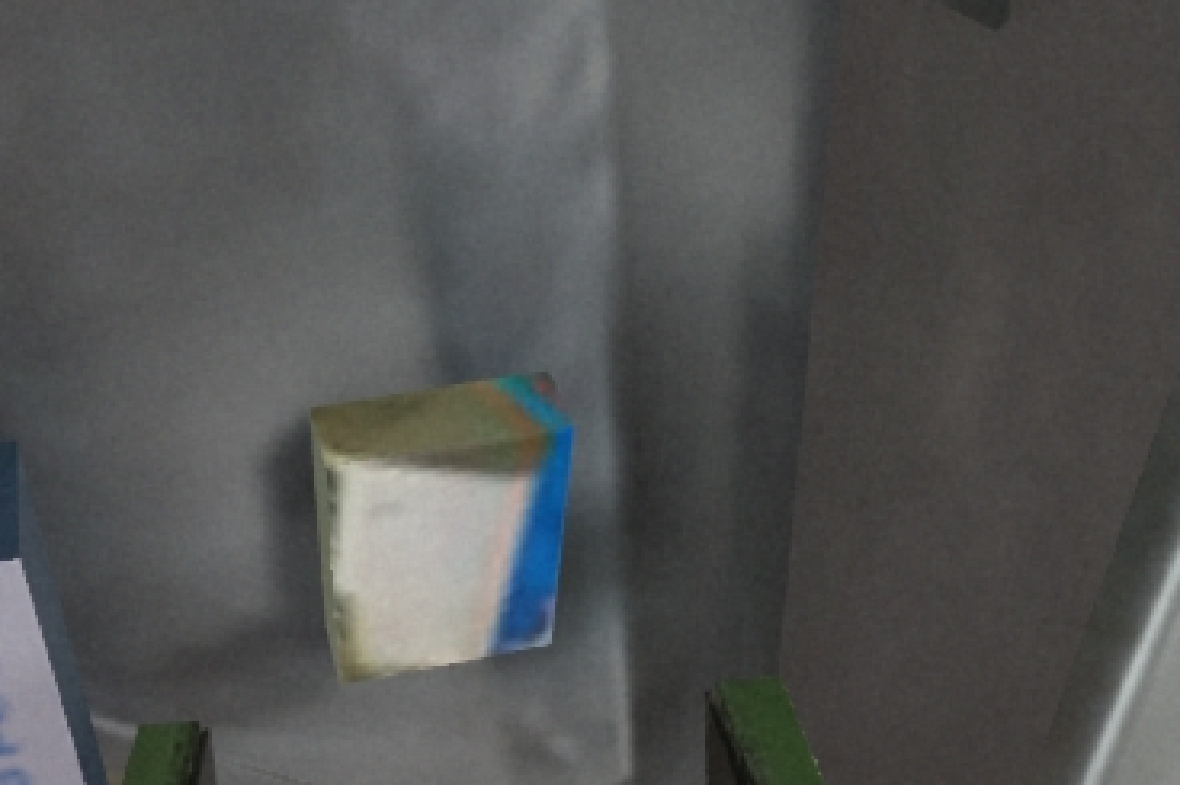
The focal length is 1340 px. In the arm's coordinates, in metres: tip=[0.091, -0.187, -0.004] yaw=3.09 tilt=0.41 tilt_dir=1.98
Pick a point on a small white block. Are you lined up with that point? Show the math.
Small white block: at (415, 578)
Going straight down, the gripper lands at: (389, 520)
Offset right in the picture: about 0.003 m
Offset up in the picture: about -0.014 m
Picture right, in the arm's axes = (cos(yaw), sin(yaw)) = (cos(3.09), sin(3.09)) = (-0.999, 0.052)
Picture up, in the arm's axes = (-sin(yaw), cos(yaw)) = (-0.052, -0.999)
Move = offset right * picture right + offset up * picture up = 0.003 * (-0.999, 0.052) + (-0.014) * (-0.052, -0.999) = (-0.002, 0.014) m
Goal = tip + move = (0.091, -0.187) + (-0.002, 0.014) = (0.089, -0.173) m
Distance to move = sqrt((-0.002)^2 + 0.014^2) = 0.014 m
Lined up (within 0.02 m)? 0.014 < 0.02, so yes
